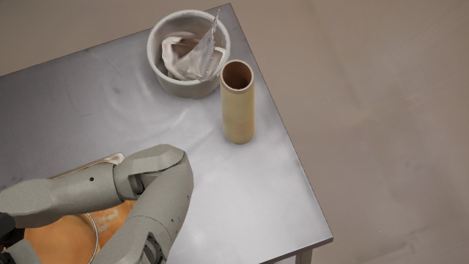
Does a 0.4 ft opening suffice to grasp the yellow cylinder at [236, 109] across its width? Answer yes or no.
yes
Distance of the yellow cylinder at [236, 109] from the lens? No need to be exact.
around 9 ft
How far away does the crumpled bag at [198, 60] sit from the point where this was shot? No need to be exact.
around 10 ft
